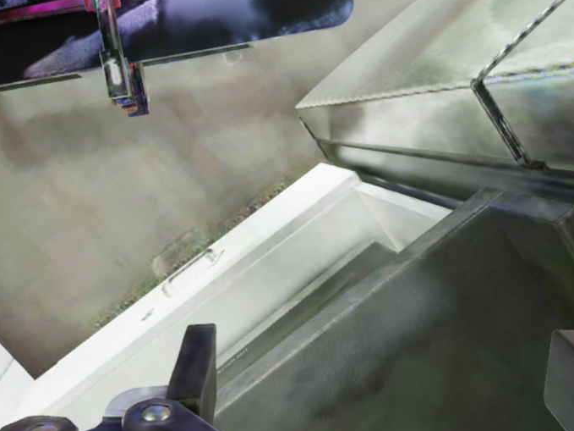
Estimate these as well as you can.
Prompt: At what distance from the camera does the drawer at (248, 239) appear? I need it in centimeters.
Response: Approximately 109.8 cm

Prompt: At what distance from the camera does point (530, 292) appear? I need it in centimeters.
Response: Approximately 56.2 cm

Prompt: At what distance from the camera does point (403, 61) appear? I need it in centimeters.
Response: Approximately 80.0 cm

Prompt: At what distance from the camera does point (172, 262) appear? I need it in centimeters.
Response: Approximately 136.6 cm

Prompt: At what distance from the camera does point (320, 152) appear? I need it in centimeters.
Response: Approximately 139.1 cm

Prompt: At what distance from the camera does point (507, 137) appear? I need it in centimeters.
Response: Approximately 53.2 cm

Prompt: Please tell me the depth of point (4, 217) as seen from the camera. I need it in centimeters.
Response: Approximately 128.7 cm

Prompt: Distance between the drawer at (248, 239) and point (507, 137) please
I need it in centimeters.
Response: Approximately 63.4 cm

